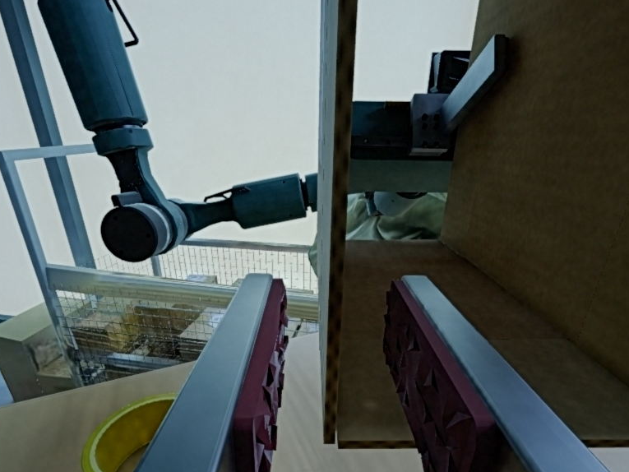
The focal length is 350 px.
Is the camera closer to the grey wire mesh rack @ <85, 278> than to point <340, 373>? Return JSON.
Answer: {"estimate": false}
What's the difference between how far point <9, 1> is and how far point <590, 156> is from the camera? (in centimeters) Roughly is fine. Return JSON.
Answer: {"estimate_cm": 119}
How far is point <275, 453> from me, looking through this camera? (in centimeters) Roughly is fine. Return JSON.
Answer: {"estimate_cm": 26}
I'm trying to tell which is farther from the camera, point <39, 108> or point <516, 350>. Return JSON.
Answer: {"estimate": "point <39, 108>"}
In this picture, how far from the camera is point <496, 101>? (in centimeters) Roughly is fine. Return JSON.
Answer: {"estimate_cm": 20}
how far point <39, 108> from the grey wire mesh rack @ <85, 278>
(in centimeters) Roughly is fine. Return JSON.
Answer: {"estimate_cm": 82}
